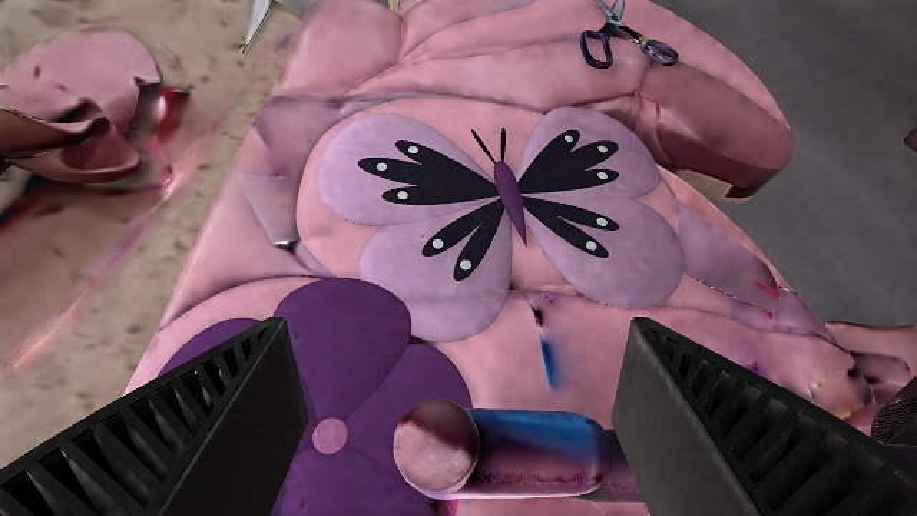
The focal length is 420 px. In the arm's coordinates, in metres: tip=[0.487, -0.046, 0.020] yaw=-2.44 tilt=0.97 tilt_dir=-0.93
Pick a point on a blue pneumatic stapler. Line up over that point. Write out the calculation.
Blue pneumatic stapler: at (526, 440)
Where the gripper would land: (438, 421)
Offset right in the image ~ 0.040 m
Offset up in the image ~ -0.005 m
Image right, in the arm's axes = (cos(yaw), sin(yaw)) = (cos(-2.44), sin(-2.44)) = (-0.764, -0.645)
Image up, in the arm's axes = (-sin(yaw), cos(yaw)) = (0.645, -0.764)
Move = offset right * image right + offset up * image up = 0.040 * (-0.764, -0.645) + (-0.005) * (0.645, -0.764) = (-0.034, -0.022) m
Target = tip + move = (0.487, -0.046) + (-0.034, -0.022) = (0.453, -0.068) m
Distance to move = sqrt((-0.034)**2 + (-0.022)**2) = 0.040 m
Lined up already (within 0.02 m)? 0.040 >= 0.02, so no
